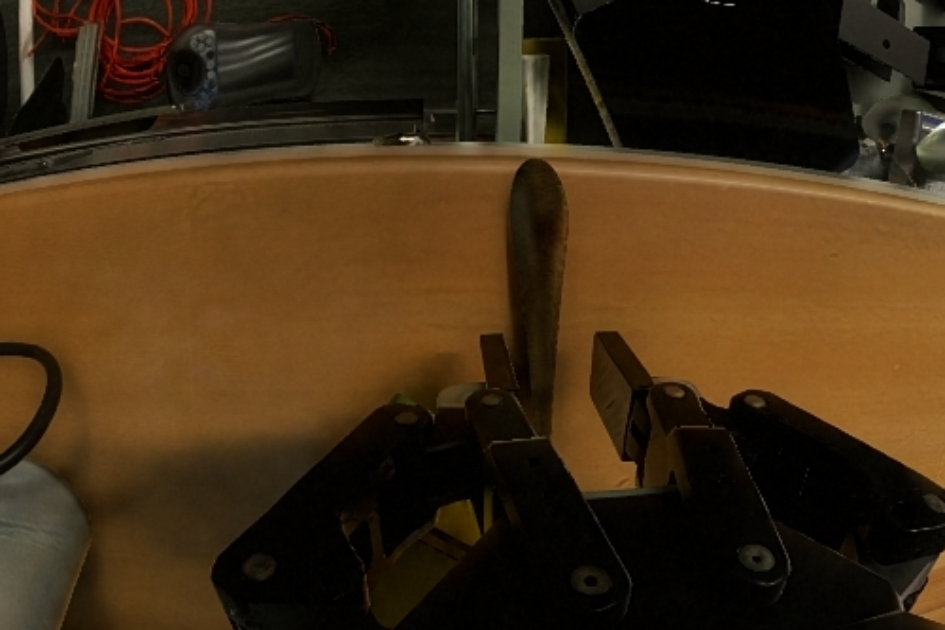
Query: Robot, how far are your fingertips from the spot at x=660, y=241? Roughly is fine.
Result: Approximately 2 inches.
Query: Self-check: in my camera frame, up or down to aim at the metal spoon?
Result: Up.
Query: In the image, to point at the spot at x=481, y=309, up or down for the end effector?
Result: Up.
